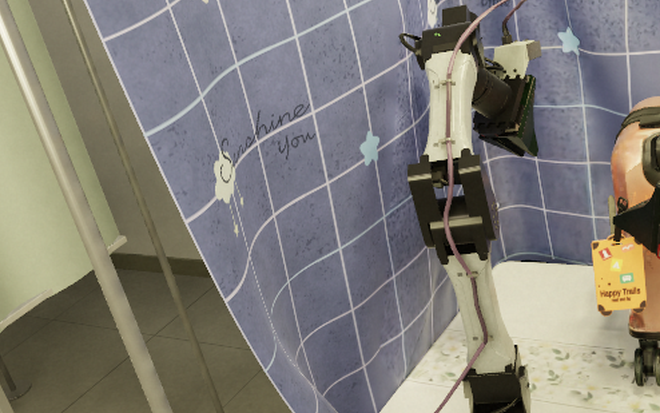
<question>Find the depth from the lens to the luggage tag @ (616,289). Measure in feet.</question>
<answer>4.1 feet.</answer>
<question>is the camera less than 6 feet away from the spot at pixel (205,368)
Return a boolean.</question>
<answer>False</answer>
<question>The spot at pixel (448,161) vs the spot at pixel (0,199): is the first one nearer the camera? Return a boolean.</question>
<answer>True</answer>
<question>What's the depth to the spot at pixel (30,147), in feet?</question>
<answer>7.5 feet.</answer>
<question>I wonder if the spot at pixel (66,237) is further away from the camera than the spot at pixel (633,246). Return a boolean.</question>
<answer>True</answer>
